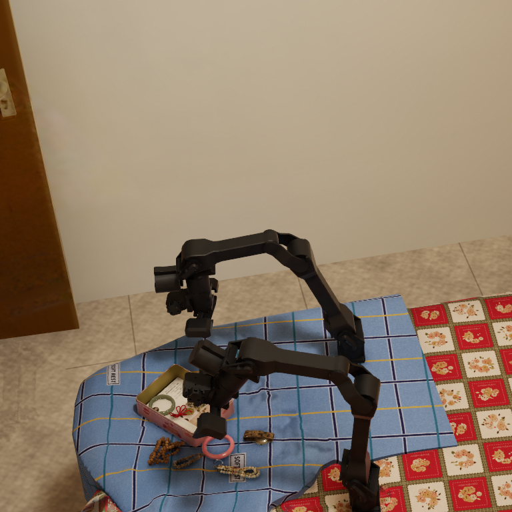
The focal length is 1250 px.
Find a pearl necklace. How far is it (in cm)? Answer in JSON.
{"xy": [235, 469], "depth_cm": 293.9}
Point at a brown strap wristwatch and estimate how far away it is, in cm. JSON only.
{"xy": [258, 436], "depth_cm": 300.0}
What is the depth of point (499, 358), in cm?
317.0
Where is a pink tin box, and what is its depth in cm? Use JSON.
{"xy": [149, 392], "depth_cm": 312.6}
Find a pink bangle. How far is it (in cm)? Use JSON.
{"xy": [208, 441], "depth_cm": 302.7}
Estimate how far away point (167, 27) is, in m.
3.737
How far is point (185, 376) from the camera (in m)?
2.676
